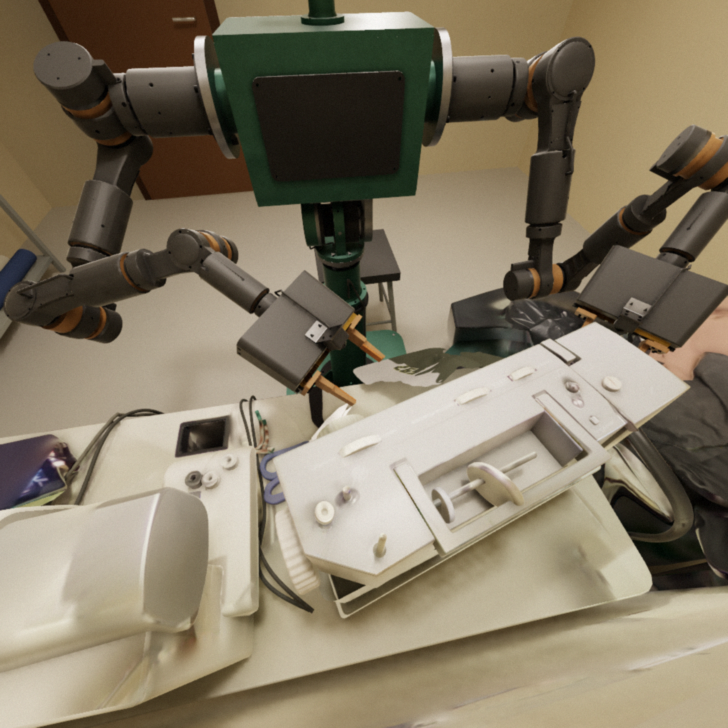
> Would the grey sewing machine at pixel (x=352, y=545) be farther from the viewpoint than the cord at pixel (x=102, y=443)?
(1) Yes
(2) No
2
> Estimate the distance from the camera to the spot at pixel (x=473, y=119).
(1) 620 mm
(2) 382 mm
(3) 1630 mm
(4) 1005 mm
1
> Assess if the spot at pixel (x=44, y=617) is at a larger distance from the camera than the spot at pixel (x=414, y=590).
(1) No
(2) Yes
1
